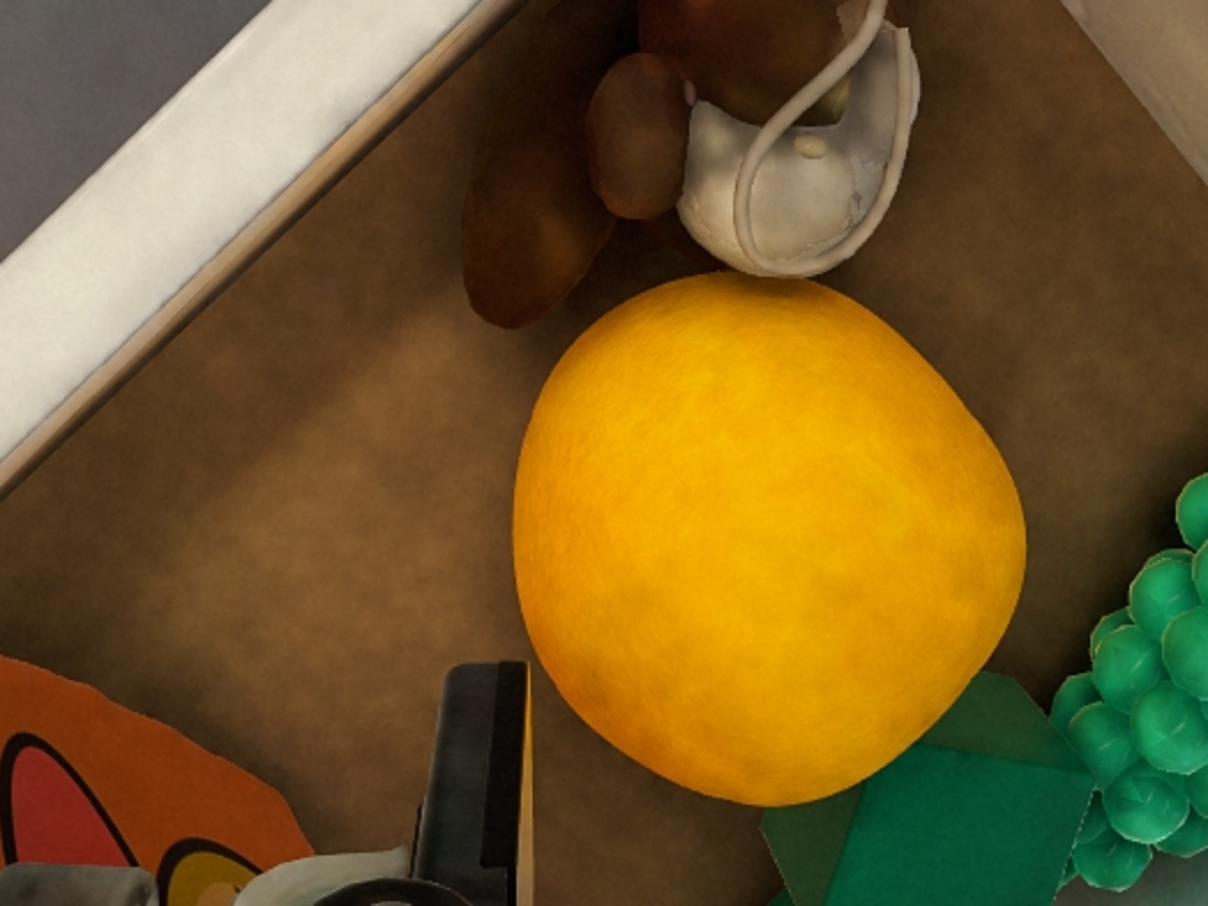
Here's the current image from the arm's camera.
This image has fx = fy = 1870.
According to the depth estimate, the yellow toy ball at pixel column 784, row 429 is 8 inches from the camera.
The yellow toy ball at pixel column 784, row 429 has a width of 2 inches.
